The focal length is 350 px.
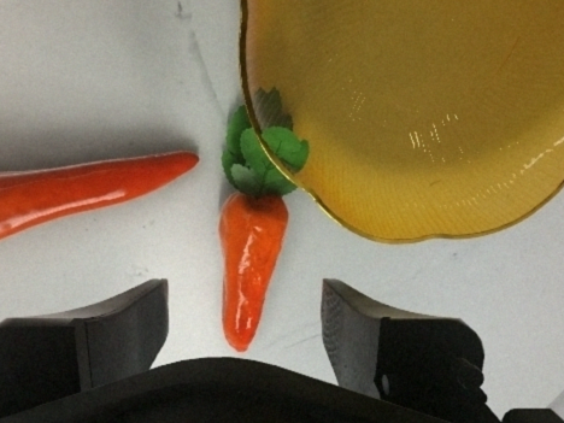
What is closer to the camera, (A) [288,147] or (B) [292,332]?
(A) [288,147]

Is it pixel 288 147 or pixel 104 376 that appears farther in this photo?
pixel 288 147

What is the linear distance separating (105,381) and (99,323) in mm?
17

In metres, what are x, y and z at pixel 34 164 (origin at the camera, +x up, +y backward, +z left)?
(0.026, -0.186, 0.139)

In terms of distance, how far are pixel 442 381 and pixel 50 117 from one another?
0.679ft

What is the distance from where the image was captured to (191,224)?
0.740ft

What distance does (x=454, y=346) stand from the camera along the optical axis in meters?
0.083

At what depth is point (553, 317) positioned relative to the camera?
362 mm

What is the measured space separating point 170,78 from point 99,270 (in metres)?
0.132

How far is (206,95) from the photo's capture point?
0.193 metres

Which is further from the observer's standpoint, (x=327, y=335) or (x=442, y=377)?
(x=327, y=335)

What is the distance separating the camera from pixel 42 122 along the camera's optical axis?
0.586 feet

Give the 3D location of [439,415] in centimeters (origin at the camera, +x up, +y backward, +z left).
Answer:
(-4.5, -7.9, -3.4)

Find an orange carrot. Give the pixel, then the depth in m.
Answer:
[254, 200], 0.211 m

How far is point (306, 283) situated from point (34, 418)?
22.3cm

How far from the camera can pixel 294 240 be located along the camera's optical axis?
0.821 feet

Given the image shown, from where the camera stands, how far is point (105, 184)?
0.578 ft

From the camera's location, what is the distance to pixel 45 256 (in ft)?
0.692
